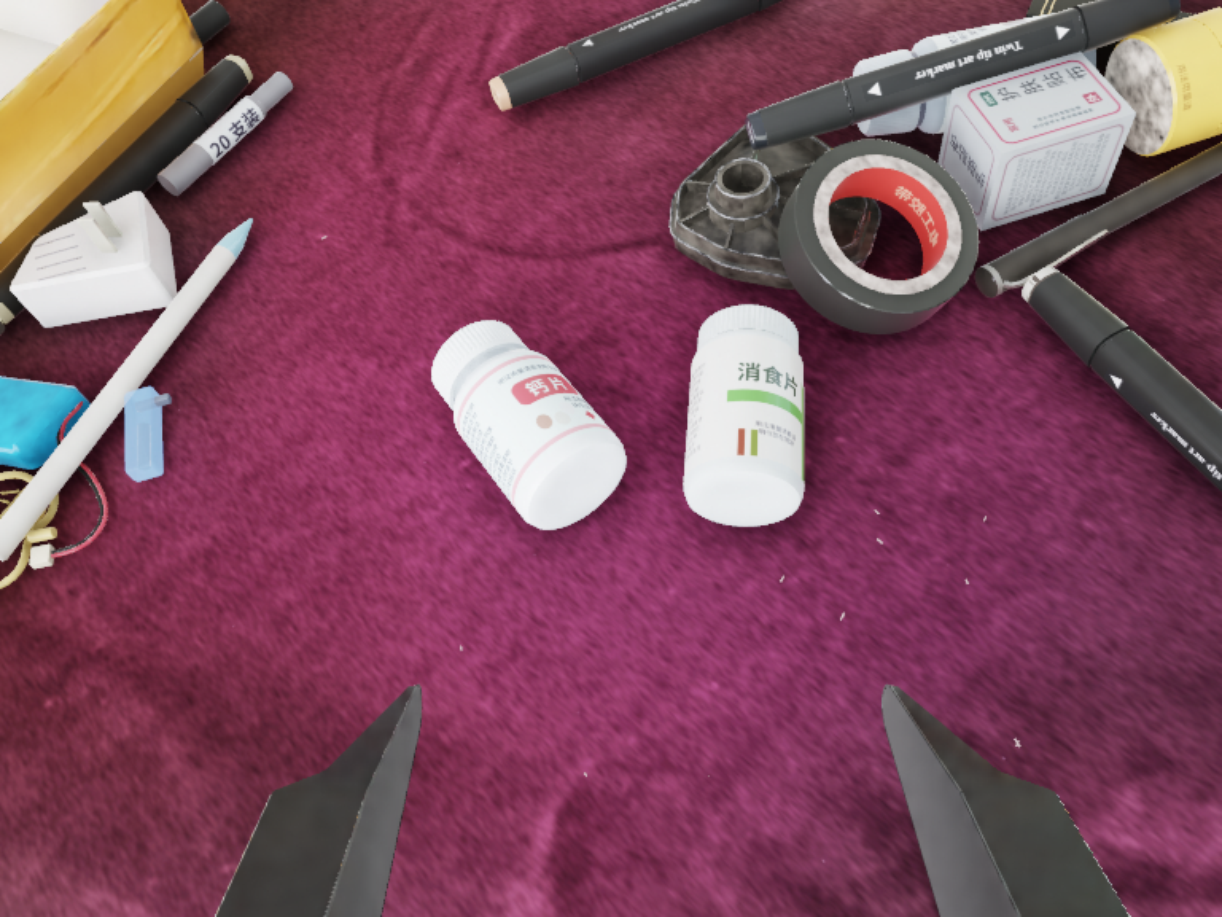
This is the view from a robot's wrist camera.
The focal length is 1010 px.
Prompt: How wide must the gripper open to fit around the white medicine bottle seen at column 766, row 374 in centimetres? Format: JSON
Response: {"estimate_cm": 3.3}

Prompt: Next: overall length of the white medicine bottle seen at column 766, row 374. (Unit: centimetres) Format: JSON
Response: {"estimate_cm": 5.7}

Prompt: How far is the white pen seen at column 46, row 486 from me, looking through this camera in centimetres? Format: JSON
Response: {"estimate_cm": 32.4}

